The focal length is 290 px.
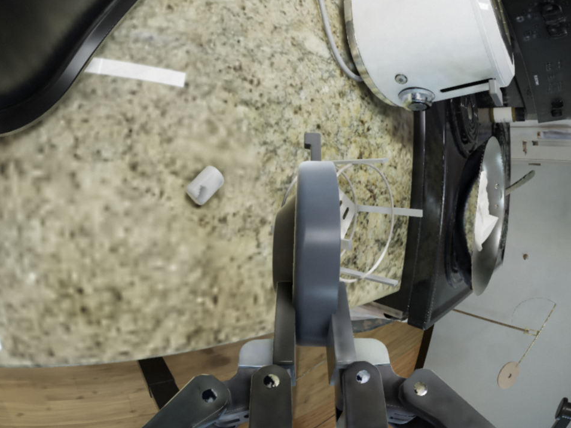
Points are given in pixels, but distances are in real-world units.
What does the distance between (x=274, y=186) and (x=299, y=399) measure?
183.3cm

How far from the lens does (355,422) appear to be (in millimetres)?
62

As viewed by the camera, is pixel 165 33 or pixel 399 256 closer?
pixel 165 33

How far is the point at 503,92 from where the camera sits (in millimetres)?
654

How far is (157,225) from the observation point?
0.214m

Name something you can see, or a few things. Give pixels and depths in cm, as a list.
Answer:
- range knob (548, 15): 26.0 cm
- grey power cord (342, 64): 31.6 cm
- small rounded cylinder (199, 192): 21.8 cm
- wire rack (351, 206): 33.7 cm
- silver frying pan (473, 261): 53.1 cm

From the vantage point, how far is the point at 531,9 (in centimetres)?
27.9

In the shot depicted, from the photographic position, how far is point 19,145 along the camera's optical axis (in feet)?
0.455

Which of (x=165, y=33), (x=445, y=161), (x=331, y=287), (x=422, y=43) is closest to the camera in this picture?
(x=331, y=287)

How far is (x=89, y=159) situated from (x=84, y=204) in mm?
34

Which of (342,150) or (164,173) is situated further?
(342,150)

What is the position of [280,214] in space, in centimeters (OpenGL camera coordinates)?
(-0.2, 0.0, -12.7)

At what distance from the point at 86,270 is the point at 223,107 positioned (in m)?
0.177

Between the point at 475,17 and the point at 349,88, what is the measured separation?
7.13 inches

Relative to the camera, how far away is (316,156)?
0.521 feet

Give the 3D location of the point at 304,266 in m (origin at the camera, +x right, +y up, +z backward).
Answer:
(0.006, -0.018, -0.095)

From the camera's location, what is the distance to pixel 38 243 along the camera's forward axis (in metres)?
0.155

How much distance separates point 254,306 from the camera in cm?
28.0
